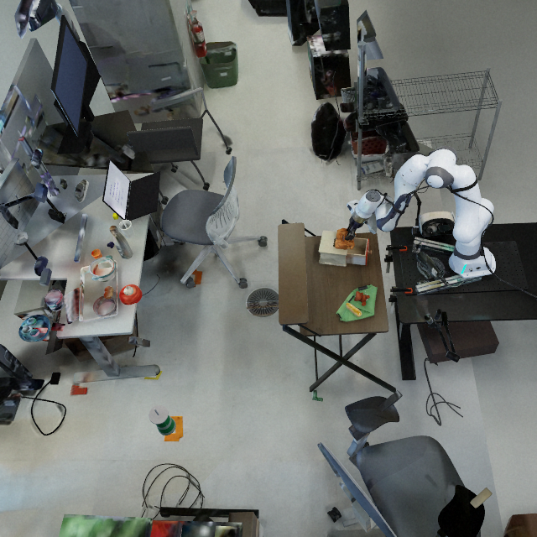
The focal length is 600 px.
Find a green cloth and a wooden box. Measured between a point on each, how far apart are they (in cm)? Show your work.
Green cloth: at (346, 312), depth ≈ 307.8 cm
Wooden box: at (362, 250), depth ≈ 328.2 cm
Difference in the image plane ≈ 34.3 cm
Depth difference = 328.2 − 307.8 = 20.4 cm
Straight-line distance = √(difference in the image plane² + depth difference²) = √(34.3² + 20.4²) = 39.9 cm
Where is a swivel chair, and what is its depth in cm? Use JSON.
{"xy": [204, 213], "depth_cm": 390.7}
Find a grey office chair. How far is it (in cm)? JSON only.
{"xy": [413, 497], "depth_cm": 270.5}
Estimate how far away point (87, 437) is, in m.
3.592
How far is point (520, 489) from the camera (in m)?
3.194
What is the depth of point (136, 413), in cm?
365.0
